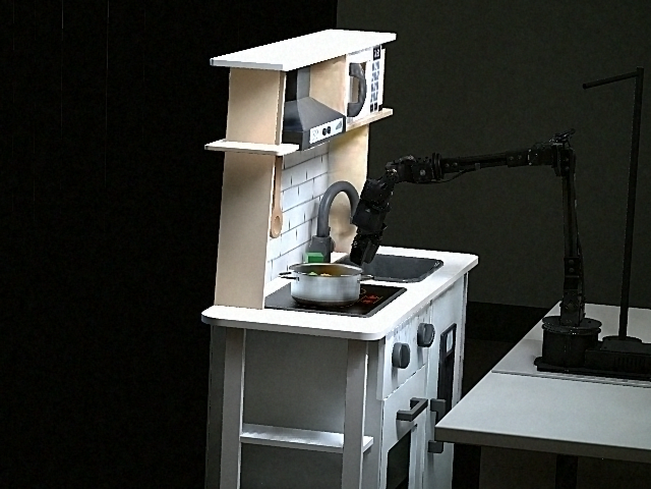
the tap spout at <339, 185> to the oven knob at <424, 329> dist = 0.40 metres
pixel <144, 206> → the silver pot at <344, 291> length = 1.69 metres
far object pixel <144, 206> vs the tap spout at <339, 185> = pixel <144, 206>
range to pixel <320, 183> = 4.46 metres
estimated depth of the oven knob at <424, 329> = 4.11 metres
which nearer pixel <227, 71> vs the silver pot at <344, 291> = the silver pot at <344, 291>
